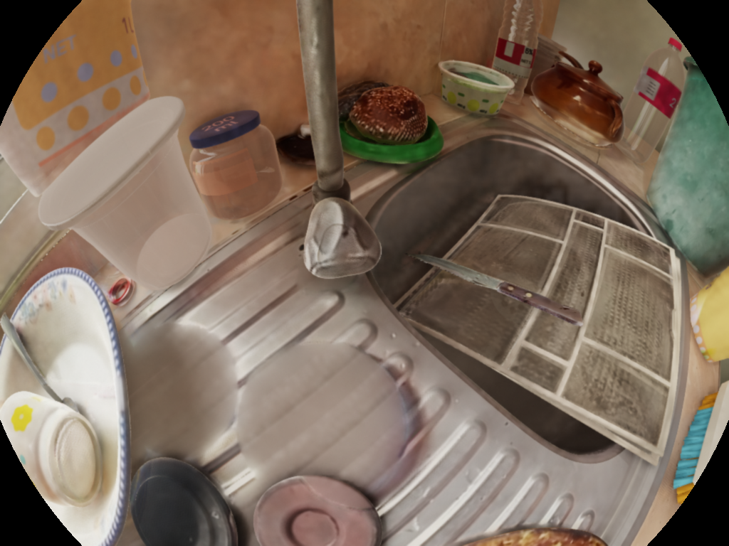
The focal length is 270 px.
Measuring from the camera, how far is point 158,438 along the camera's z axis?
124 mm

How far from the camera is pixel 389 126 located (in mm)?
247

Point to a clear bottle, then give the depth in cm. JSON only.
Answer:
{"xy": [633, 141], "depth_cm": 32.6}

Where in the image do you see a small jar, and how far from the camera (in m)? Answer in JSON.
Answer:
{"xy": [220, 172], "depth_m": 0.175}

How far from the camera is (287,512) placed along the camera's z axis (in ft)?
0.343

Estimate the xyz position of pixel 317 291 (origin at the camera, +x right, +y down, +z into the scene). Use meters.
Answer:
(-0.034, 0.013, 0.198)

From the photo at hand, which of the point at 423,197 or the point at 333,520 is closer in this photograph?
the point at 333,520

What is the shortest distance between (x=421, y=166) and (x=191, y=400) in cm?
31.2

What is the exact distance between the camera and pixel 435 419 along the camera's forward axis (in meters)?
0.146

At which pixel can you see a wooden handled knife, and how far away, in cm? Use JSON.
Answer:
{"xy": [436, 261], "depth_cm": 32.4}

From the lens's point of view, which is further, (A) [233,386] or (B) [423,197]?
(B) [423,197]

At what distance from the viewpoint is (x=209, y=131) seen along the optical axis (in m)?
0.169

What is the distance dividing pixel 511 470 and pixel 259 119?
0.314 metres

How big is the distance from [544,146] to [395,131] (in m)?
0.285

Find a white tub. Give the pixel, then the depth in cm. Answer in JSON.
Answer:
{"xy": [486, 89], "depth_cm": 31.0}

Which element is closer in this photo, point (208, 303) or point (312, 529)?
point (312, 529)

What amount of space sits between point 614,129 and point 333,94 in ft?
1.572

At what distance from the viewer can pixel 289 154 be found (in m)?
0.262

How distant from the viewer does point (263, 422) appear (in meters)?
0.141

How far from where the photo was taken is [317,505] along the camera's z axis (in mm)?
109

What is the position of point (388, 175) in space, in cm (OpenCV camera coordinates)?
(2.5, -10.1, 26.7)
